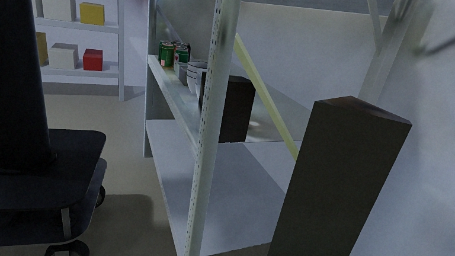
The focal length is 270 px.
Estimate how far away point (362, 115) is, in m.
0.548
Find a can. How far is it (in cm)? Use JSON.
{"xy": [164, 51], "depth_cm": 131.3}
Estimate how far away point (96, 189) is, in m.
1.118
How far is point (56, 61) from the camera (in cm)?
240.4
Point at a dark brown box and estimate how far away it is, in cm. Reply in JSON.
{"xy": [363, 162], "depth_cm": 57.9}
